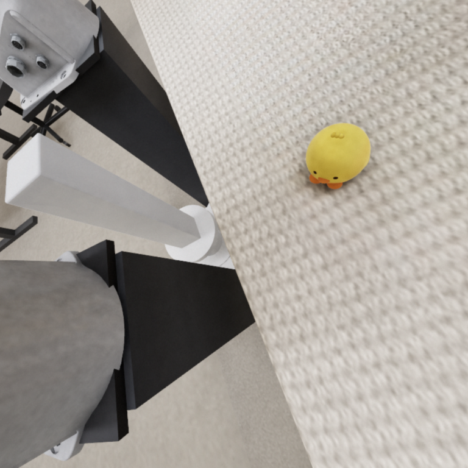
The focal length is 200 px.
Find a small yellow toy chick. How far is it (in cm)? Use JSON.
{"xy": [344, 144], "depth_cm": 11.1}
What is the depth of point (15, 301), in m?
0.137
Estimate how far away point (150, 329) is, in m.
0.206
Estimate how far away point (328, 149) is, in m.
0.115
